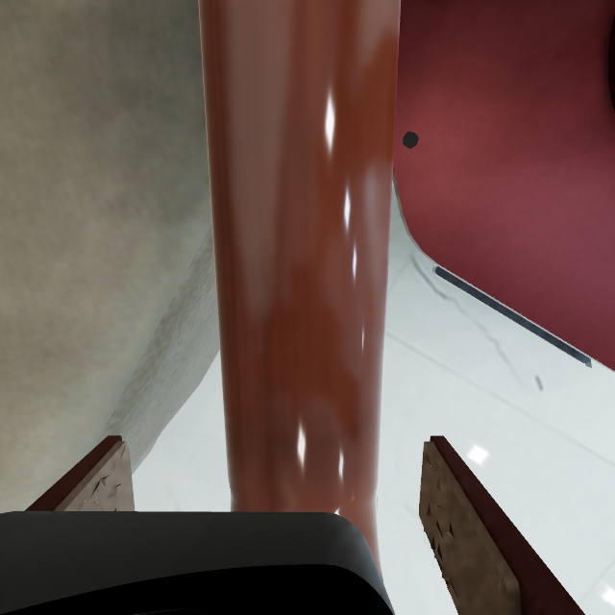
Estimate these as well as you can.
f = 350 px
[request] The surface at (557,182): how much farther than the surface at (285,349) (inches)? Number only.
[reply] 8.1
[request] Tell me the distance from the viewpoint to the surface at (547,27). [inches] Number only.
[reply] 11.2
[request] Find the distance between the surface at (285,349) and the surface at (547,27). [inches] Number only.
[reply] 14.2
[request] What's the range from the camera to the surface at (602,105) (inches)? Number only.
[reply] 11.6
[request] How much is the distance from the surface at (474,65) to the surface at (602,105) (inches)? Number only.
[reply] 4.4
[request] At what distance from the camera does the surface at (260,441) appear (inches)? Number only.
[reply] 4.2
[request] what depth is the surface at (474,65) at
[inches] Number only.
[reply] 11.4
